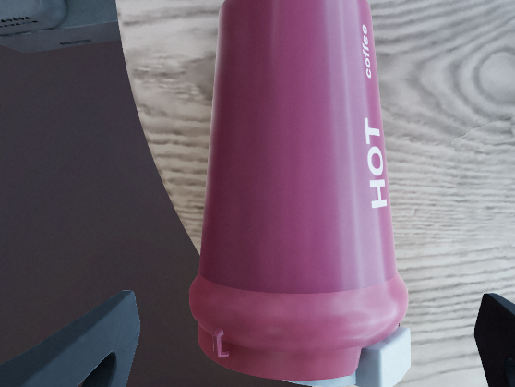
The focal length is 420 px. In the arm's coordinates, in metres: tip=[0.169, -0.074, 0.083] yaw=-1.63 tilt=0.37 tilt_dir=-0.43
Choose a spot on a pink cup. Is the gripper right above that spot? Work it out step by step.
Pink cup: pixel (336, 230)
Spot straight below the gripper: (290, 275)
Offset right in the picture ≈ 0.015 m
Offset up in the picture ≈ 0.013 m
Picture right, in the arm's axes = (cos(yaw), sin(yaw)) = (cos(-1.63), sin(-1.63)) = (-0.059, -0.998)
Picture up, in the arm's axes = (-sin(yaw), cos(yaw)) = (0.998, -0.059)
Move = offset right × picture right + offset up × picture up = 0.015 × (-0.059, -0.998) + 0.013 × (0.998, -0.059) = (0.012, -0.016) m
New position = tip + move = (0.169, -0.074) + (0.012, -0.016) = (0.181, -0.090) m
Length of the move = √(0.012² + (-0.016)²) = 0.02000 m
Lined up (within 0.02 m)? 0.02000 ≥ 0.02, so no
